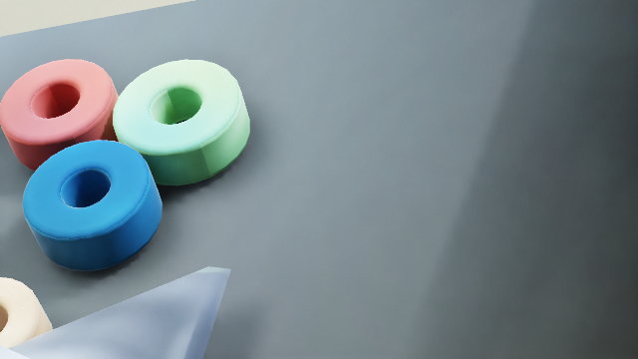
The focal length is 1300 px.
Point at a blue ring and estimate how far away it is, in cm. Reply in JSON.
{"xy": [65, 185], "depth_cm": 35.6}
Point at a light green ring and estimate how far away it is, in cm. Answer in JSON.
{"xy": [169, 163], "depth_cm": 36.0}
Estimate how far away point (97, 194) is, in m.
0.37
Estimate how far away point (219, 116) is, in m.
0.36
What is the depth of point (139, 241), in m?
0.35
